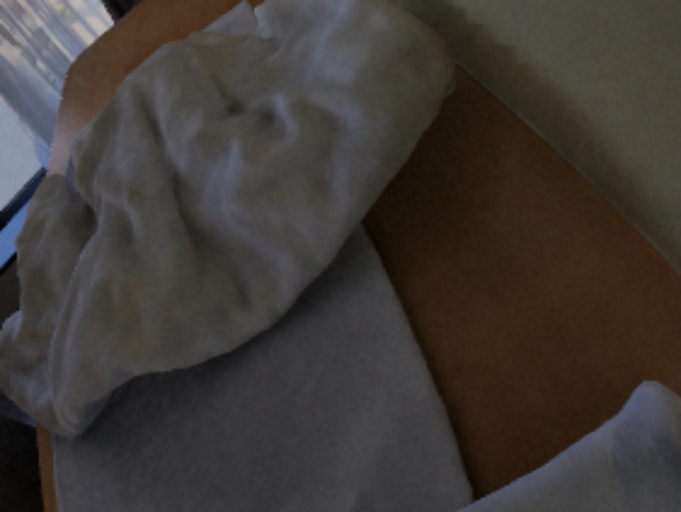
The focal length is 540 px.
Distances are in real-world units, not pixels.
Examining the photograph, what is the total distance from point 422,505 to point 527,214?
20.0 cm

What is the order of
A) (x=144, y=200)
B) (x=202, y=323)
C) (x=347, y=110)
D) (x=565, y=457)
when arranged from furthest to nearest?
(x=144, y=200), (x=202, y=323), (x=347, y=110), (x=565, y=457)

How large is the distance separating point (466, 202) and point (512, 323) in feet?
0.338

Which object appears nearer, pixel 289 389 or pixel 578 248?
pixel 578 248

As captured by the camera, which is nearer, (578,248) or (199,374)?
(578,248)

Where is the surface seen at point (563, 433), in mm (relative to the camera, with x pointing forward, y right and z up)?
(263, 120, -96)

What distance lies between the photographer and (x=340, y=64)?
0.371 m

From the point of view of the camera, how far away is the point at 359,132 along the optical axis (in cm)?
33.5

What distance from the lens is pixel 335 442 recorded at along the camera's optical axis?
1.032 ft

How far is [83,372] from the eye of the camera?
36.5cm

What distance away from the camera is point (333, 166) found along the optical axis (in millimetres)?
348

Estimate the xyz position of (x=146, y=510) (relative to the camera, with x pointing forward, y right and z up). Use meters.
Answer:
(0.358, -0.153, -0.185)

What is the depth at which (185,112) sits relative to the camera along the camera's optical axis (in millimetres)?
432

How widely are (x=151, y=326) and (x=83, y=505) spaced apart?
18.5 centimetres

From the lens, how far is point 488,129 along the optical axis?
402 mm

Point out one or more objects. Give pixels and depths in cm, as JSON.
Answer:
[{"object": "crumpled white towel", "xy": [338, 66], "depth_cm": 37.1}]

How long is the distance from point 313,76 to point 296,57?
5.4 centimetres

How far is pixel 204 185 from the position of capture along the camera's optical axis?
1.324 ft
